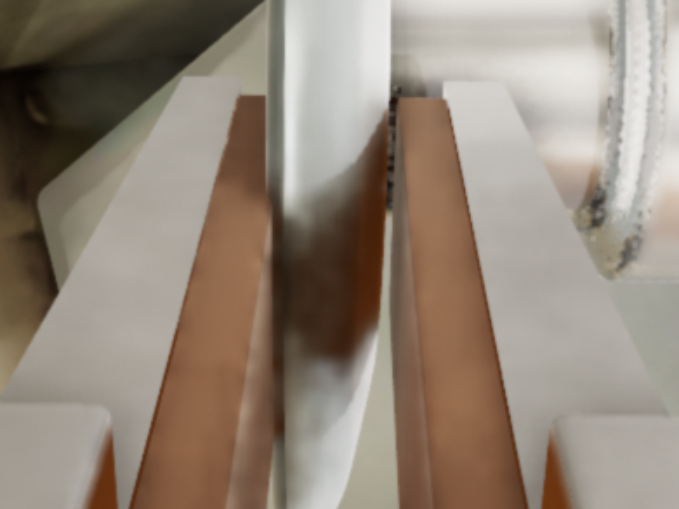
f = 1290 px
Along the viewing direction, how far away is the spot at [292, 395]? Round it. 7cm
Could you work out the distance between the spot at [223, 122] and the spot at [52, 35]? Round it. 115cm
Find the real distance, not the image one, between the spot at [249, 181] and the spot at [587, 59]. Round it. 3cm
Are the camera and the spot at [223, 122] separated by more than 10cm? no
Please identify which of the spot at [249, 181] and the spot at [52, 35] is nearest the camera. the spot at [249, 181]
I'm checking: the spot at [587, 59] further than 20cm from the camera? no
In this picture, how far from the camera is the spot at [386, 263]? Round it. 65cm
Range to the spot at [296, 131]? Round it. 6cm
